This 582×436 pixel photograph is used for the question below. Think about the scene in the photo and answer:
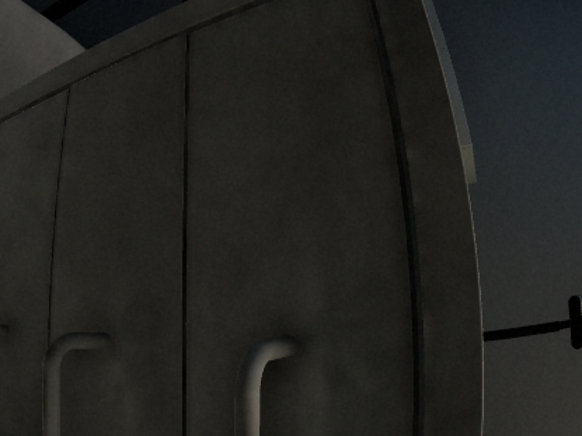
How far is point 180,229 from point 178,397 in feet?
0.196

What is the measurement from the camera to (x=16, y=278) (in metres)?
0.193

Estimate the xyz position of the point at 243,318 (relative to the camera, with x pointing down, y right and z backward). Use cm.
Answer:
(3.2, -1.4, -14.0)

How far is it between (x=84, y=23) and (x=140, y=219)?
1.554 m

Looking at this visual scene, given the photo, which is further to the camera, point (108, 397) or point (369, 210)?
point (108, 397)

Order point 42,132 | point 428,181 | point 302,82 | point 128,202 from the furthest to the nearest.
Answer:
point 42,132 > point 128,202 > point 302,82 > point 428,181

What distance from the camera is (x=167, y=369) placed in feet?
0.482

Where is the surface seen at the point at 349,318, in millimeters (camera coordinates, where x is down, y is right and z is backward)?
(29, 17, -127)

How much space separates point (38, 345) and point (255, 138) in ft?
0.449

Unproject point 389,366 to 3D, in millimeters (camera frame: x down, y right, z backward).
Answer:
(41, 28, -119)

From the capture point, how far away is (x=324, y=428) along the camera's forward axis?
0.123 meters

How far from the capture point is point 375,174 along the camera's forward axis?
0.432ft

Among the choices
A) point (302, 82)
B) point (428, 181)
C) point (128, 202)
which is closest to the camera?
point (428, 181)

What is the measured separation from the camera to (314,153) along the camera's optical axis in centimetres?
14.1

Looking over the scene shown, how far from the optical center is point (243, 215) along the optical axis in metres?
0.147

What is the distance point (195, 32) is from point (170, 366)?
13.2 centimetres

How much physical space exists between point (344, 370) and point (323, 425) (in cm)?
1.8

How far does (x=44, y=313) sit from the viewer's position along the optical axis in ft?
0.588

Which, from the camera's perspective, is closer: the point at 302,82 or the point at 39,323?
the point at 302,82

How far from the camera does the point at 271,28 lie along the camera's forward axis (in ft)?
0.515

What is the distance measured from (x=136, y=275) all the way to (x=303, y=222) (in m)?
0.068

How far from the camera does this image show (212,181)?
6.10 inches
